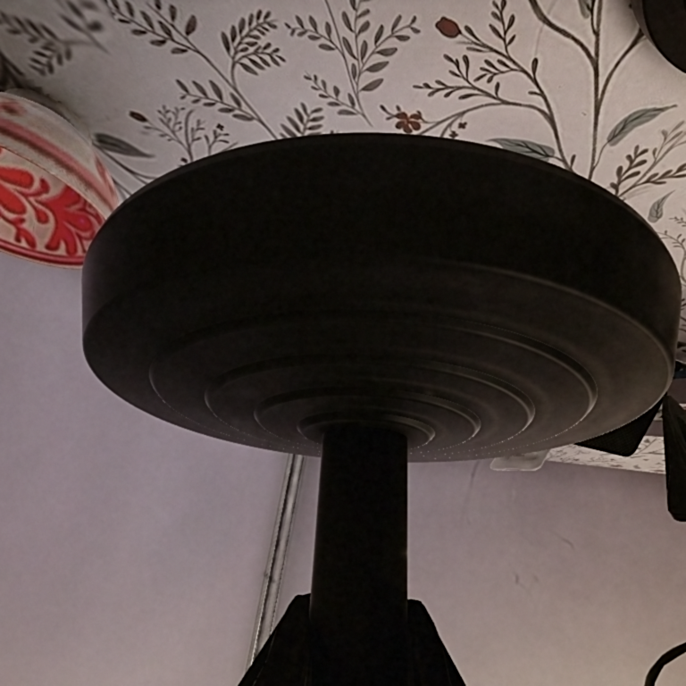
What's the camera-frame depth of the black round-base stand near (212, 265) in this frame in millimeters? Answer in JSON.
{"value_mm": 56}
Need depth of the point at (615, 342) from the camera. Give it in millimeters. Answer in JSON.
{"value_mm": 66}
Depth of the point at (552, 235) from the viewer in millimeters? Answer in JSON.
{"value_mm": 55}
